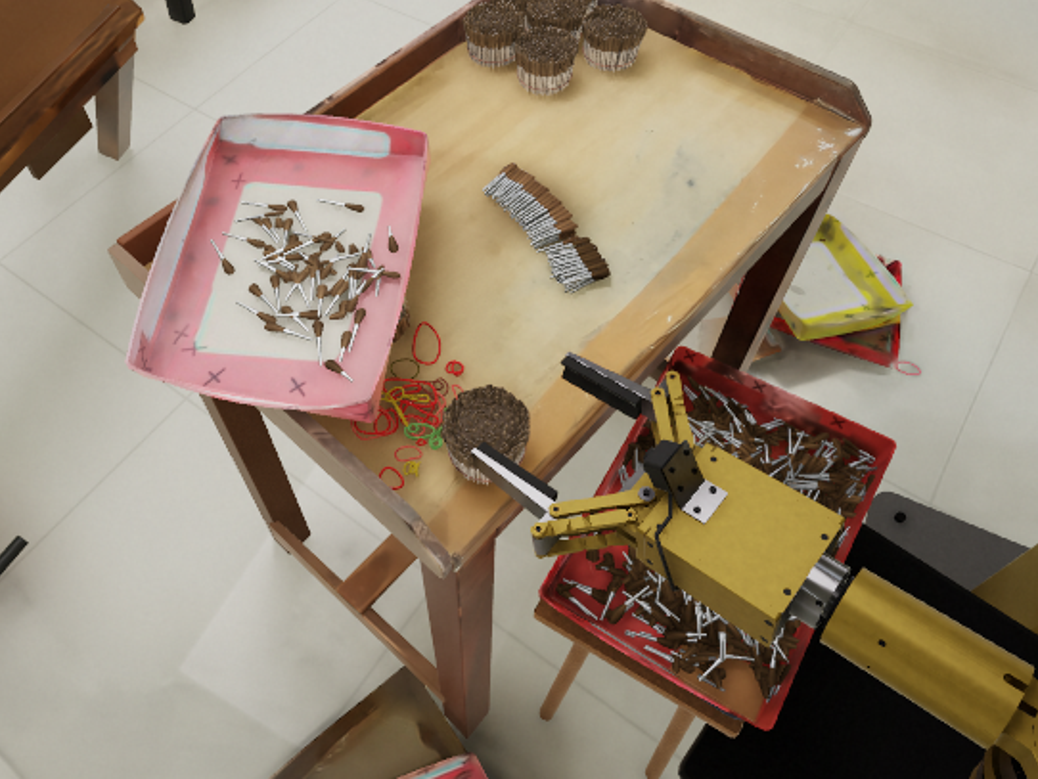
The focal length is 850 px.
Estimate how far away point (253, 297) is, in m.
0.780
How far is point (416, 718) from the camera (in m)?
1.290
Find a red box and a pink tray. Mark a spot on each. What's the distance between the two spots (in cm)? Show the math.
Red box: at (751, 701), depth ≈ 79.1 cm
Pink tray: at (184, 299), depth ≈ 78.2 cm
Difference in the image plane ≈ 64.7 cm
Depth difference = 79.1 - 78.2 = 0.9 cm
Total distance = √(difference in the image plane² + depth difference²) = √(64.7² + 0.9²) = 64.7 cm
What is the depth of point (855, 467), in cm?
88.7
